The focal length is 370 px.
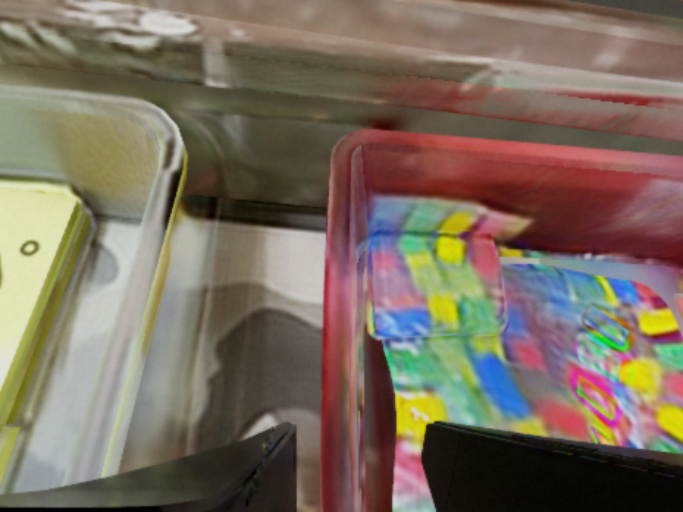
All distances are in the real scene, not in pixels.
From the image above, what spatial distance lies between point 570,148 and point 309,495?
15.0cm

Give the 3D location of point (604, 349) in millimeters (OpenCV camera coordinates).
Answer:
(107, 39, 165)

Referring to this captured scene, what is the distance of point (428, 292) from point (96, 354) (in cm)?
12.9

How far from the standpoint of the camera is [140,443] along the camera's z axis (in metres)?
0.125

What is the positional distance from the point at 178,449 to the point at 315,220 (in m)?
0.105

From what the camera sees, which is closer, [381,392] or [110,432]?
[110,432]

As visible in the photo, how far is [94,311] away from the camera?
5.41 inches

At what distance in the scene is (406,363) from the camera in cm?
13.7

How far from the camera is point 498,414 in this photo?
133 millimetres

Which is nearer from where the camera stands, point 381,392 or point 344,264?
point 344,264

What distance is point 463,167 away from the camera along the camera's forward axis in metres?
0.133

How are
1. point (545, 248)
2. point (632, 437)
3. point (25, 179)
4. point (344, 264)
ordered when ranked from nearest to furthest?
point (344, 264)
point (25, 179)
point (632, 437)
point (545, 248)

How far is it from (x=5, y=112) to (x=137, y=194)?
0.151 ft

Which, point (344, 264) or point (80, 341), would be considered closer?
point (344, 264)

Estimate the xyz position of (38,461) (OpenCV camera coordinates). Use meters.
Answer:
(-0.103, 0.069, 0.117)

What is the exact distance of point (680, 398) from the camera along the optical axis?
0.163 meters

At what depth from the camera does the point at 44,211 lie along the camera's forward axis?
0.435 feet

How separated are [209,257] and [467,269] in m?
0.108

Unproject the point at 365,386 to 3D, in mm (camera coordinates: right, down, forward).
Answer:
(8, 50, 145)

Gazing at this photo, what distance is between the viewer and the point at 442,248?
0.515 feet

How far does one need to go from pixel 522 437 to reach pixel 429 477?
0.127 feet

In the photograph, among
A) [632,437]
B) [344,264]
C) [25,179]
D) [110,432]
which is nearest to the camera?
[110,432]

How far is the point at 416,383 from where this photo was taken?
132 millimetres
